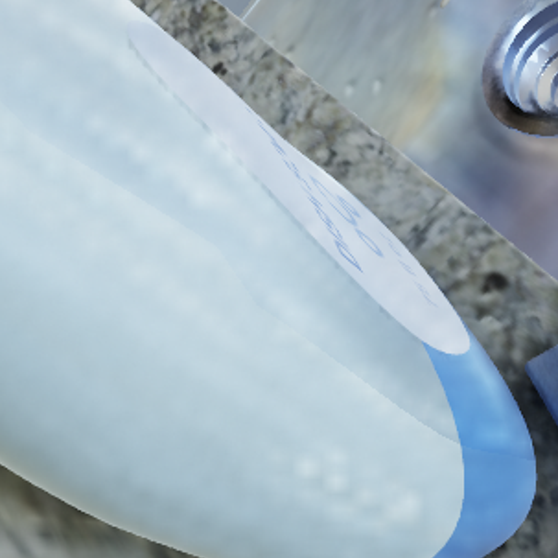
> Which of pixel (345, 525) and pixel (179, 433) is at the front, depth-wise?
Pixel (179, 433)
> Farther one, pixel (476, 28) or pixel (58, 2)?
Pixel (476, 28)
> distance pixel (15, 186) and pixel (179, 433)
Give it in millimeters.
~39 millimetres
> Does the camera see pixel (383, 446) from a shorter distance than pixel (65, 253)? Yes or no?
No
